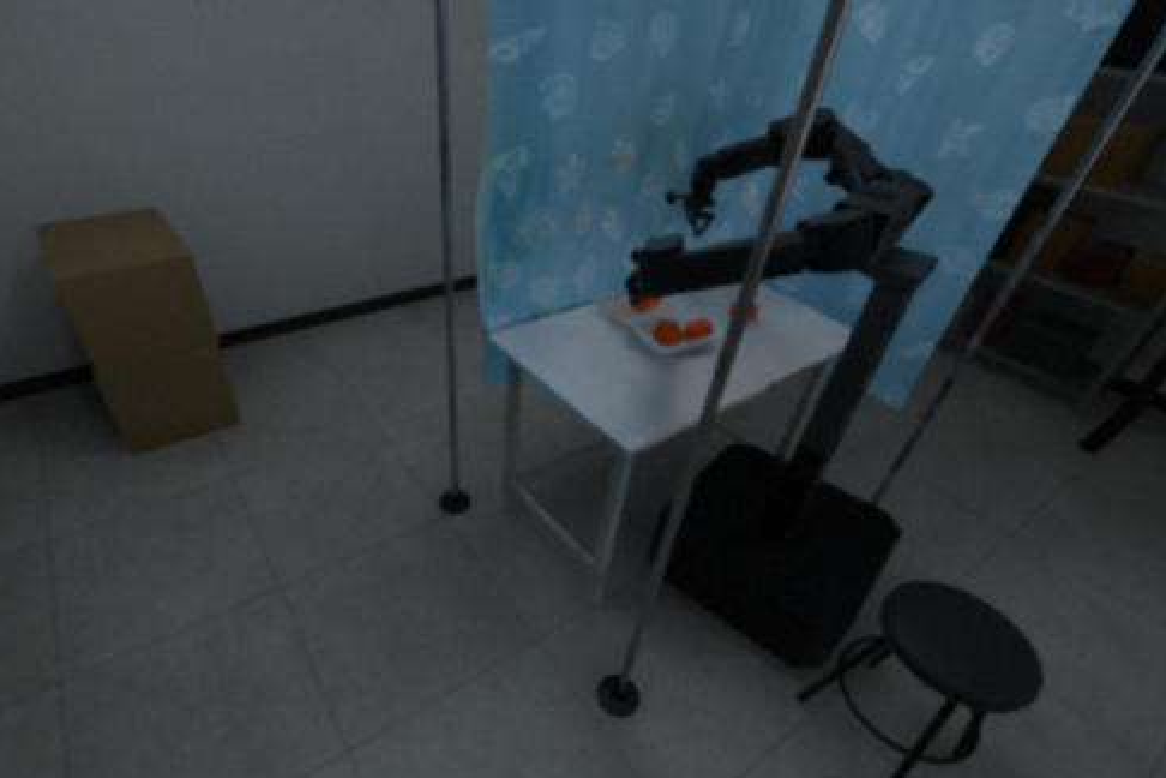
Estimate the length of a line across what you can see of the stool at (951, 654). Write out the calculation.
Physical span ~ 42.1 cm
Opposite edges: (866, 727), (1002, 612)
Span in the image = sqrt((1002 - 866)**2 + (727 - 612)**2) = 178 px
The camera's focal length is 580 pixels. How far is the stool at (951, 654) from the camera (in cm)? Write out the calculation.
Depth = focal length * physical span / span in the image = 580 * 42.1 / 178 = 137.2 cm
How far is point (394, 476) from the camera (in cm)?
231.2
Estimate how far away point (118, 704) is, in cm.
158.2
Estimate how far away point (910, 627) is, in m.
1.343
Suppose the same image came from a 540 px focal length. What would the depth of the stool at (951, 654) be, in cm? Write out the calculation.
Depth = focal length * physical span / span in the image = 540 * 42.1 / 178 = 127.7 cm
